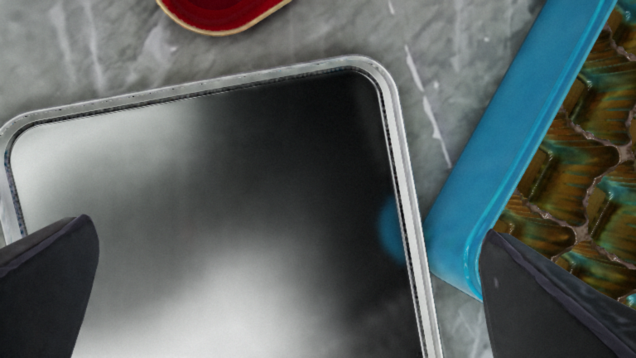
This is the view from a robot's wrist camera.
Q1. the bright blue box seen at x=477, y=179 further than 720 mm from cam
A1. no

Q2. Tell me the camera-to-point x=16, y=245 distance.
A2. 124 mm

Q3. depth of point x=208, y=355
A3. 323 mm

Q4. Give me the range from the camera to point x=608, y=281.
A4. 337 mm

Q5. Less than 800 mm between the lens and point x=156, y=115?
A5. yes

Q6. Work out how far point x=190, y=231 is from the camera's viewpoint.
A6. 317 mm

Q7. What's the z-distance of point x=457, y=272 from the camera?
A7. 303 mm

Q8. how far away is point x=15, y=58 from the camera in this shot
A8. 295 mm

